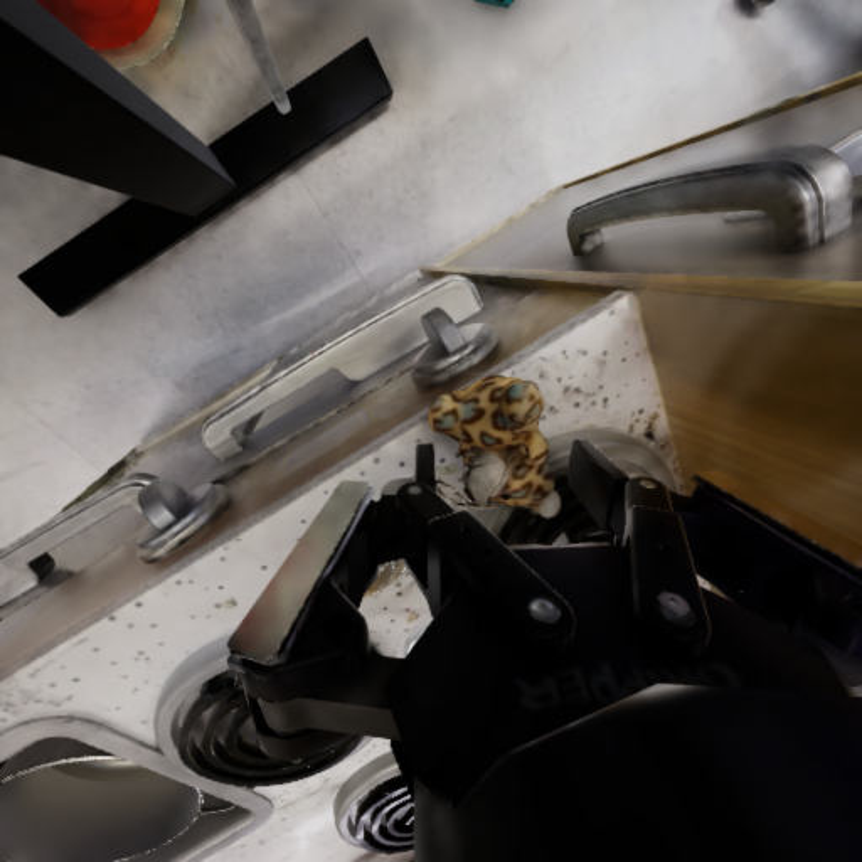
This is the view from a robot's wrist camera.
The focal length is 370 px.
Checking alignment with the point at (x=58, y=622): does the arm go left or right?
left

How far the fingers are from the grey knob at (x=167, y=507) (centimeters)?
18.3 centimeters

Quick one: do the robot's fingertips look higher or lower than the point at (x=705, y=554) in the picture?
higher

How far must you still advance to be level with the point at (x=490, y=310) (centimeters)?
14.2 centimeters

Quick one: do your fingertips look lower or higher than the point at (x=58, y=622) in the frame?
higher

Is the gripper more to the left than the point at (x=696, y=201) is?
yes

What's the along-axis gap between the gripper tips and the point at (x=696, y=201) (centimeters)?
3.6 centimeters

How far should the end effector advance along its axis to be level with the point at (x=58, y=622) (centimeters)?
1.2 centimeters

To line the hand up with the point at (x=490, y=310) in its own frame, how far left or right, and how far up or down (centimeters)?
1.8 centimeters right; 5.3 centimeters up

